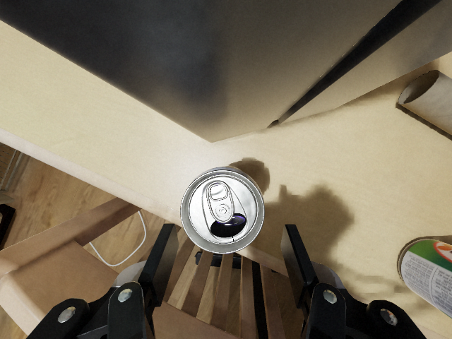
Prompt: With 70 millimeters more along my pointing direction, would I still be short of the cardboard tube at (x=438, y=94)?
A. No B. Yes
Response: B. Yes

Prompt: Advance the TCP 73 millimeters along its approach direction: would it remain short of pixel (x=198, y=143)?
A. No B. Yes
Response: B. Yes

Prompt: What's the approach distance from the fingertips to pixel (x=424, y=251)?
A. 125 millimeters B. 35 millimeters C. 18 millimeters D. 66 millimeters
Response: D. 66 millimeters

Prompt: Operator question: is the cardboard tube on the right of the gripper?
A. No B. Yes
Response: B. Yes

Prompt: Teleop check: in the wrist view, should I jog up or down to line up with the cardboard tube, and how far?
A. up: 78 millimeters B. down: 78 millimeters
Response: A. up: 78 millimeters

Prompt: In the photo, does pixel (x=424, y=251) appear to the left of the hand?
A. Yes B. No
Response: B. No

